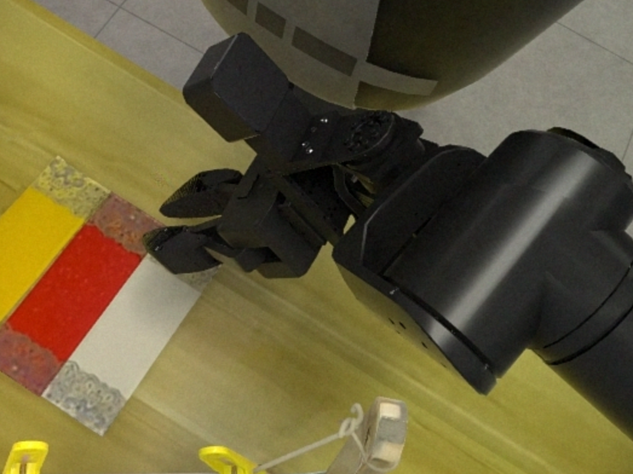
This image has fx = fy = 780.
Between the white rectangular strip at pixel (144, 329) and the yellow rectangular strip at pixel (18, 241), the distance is 15 centimeters.
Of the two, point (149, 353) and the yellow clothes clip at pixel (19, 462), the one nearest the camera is the yellow clothes clip at pixel (19, 462).
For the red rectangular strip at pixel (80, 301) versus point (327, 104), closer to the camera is the red rectangular strip at pixel (80, 301).
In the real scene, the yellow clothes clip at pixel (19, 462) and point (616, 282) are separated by 27 centimeters, point to point.
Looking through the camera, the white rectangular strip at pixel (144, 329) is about 76 centimeters away.
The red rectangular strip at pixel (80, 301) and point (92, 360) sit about 6 centimeters from each other.
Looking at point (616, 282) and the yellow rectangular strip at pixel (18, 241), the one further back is the yellow rectangular strip at pixel (18, 241).
